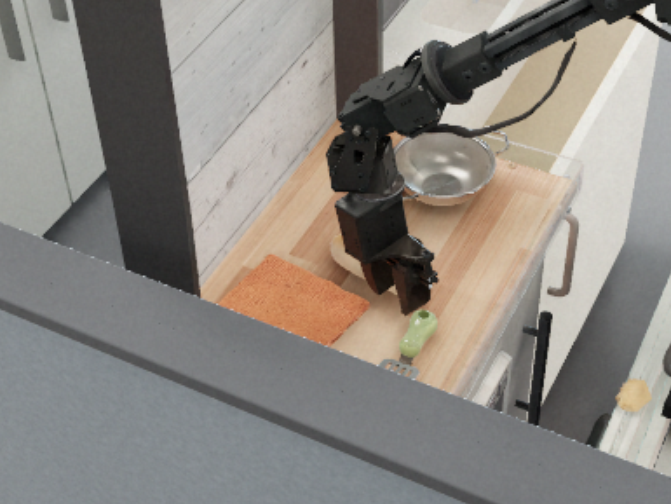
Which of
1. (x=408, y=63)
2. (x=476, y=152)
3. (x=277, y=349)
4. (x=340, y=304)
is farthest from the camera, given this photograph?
(x=476, y=152)

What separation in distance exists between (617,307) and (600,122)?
0.44 meters

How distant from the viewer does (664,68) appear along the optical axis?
2.15 meters

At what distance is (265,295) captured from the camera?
1.08m

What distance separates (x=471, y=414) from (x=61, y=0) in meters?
1.10

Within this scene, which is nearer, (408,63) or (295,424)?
(295,424)

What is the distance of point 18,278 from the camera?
85.8 cm

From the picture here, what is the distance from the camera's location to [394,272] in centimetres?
98.3

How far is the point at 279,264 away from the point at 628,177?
72.8 centimetres

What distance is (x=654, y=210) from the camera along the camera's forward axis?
190.6 centimetres

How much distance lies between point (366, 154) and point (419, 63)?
0.08 metres

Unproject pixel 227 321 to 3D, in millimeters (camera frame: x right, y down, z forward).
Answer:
(-71, 46, 824)

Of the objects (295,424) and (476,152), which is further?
(476,152)

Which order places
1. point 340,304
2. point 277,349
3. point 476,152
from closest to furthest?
point 277,349
point 340,304
point 476,152

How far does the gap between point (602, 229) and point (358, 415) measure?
0.92 meters

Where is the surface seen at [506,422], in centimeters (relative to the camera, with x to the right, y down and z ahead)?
(10.2, 10.2, 76.0)

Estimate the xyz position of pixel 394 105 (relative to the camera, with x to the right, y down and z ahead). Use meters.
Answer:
(0.041, -0.101, 0.867)

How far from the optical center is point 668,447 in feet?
3.36

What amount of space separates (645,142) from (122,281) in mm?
1342

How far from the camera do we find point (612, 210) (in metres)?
1.65

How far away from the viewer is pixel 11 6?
5.154ft

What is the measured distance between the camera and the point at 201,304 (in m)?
0.84

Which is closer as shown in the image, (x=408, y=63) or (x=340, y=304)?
(x=408, y=63)
